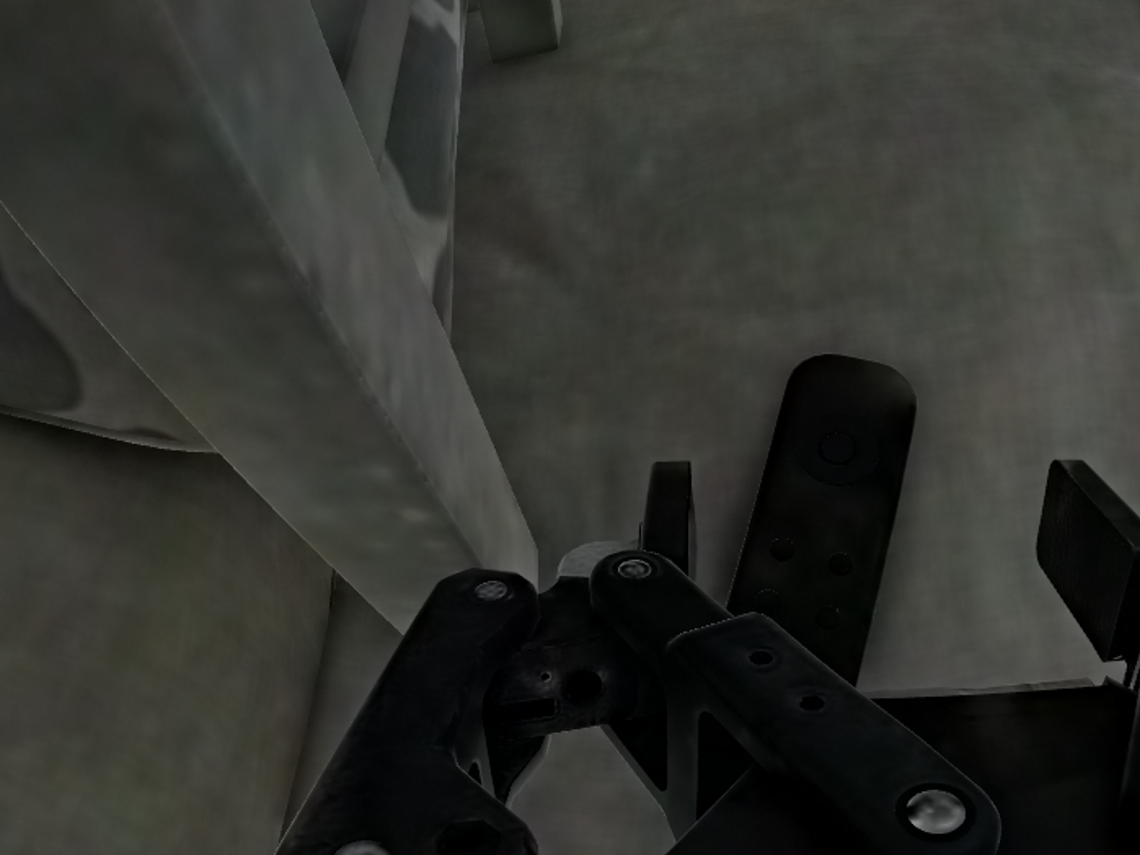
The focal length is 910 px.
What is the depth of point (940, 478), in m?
0.216
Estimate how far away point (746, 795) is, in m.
0.081
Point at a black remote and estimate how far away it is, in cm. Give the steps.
Position in the image: (783, 570)
Edge pixels: (756, 497), (893, 531)
Span in the image = √((893 - 756)² + (531 - 497)²) = 141 px
Real span ≈ 3.5 cm
Distance from the camera = focal length × real span / span in the image = 910 × 3.5 / 141 = 22.6 cm
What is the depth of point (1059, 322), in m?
0.229
